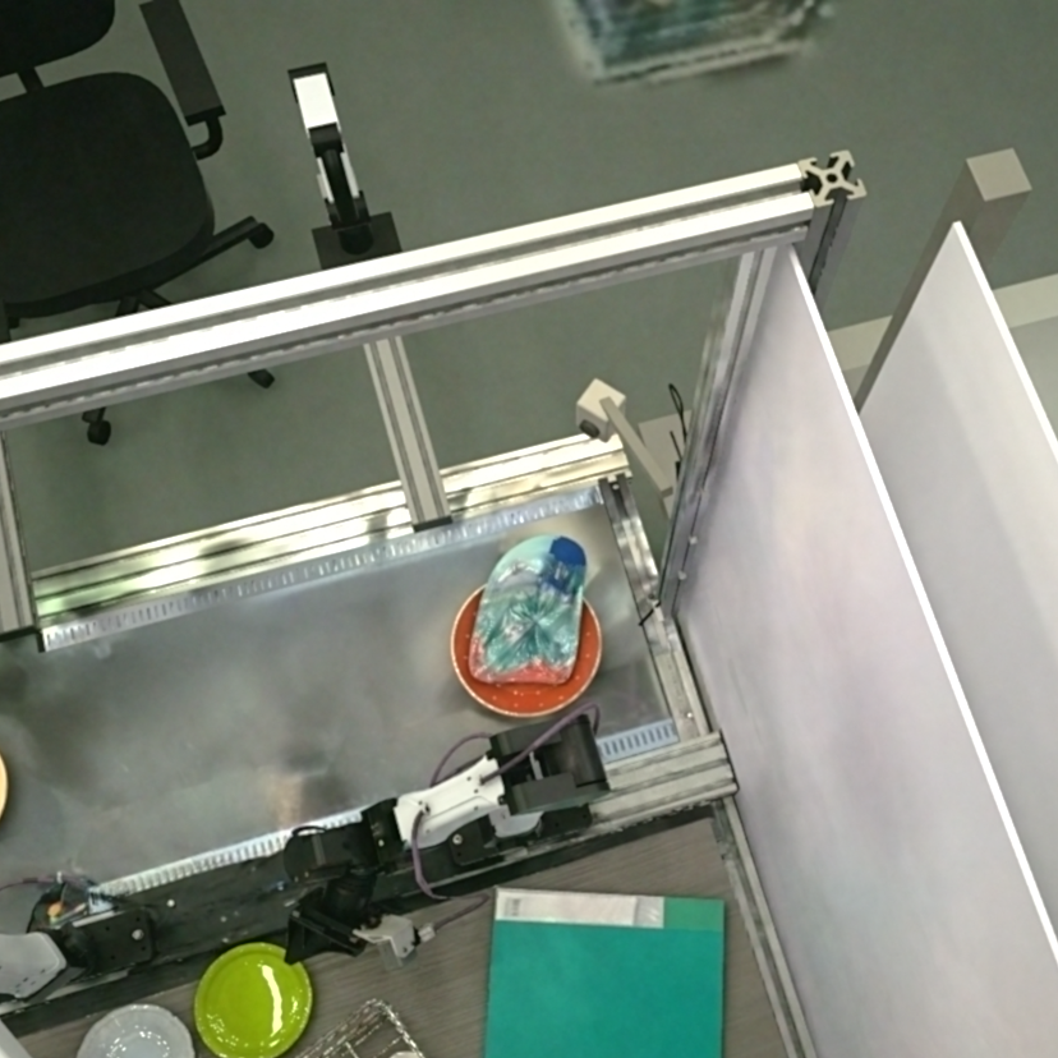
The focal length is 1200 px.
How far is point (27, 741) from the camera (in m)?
1.69
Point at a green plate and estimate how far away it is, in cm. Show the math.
Pixel: (258, 1026)
Edge pixels: (213, 964), (292, 1043)
Size in pixels = √((292 - 213)² + (1043 - 964)²) = 112 px
True size ≈ 15.0 cm
Depth = focal length · true size / size in pixels = 1200 · 15.0 / 112 = 160.7 cm
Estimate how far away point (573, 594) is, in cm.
174.1
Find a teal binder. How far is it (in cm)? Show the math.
Pixel: (562, 983)
Edge pixels: (489, 981), (721, 993)
Size in pixels = √((721 - 489)² + (993 - 981)²) = 232 px
True size ≈ 31.5 cm
Depth = focal length · true size / size in pixels = 1200 · 31.5 / 232 = 162.9 cm
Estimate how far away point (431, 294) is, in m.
0.82
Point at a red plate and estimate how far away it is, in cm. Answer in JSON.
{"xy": [528, 693], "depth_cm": 174.7}
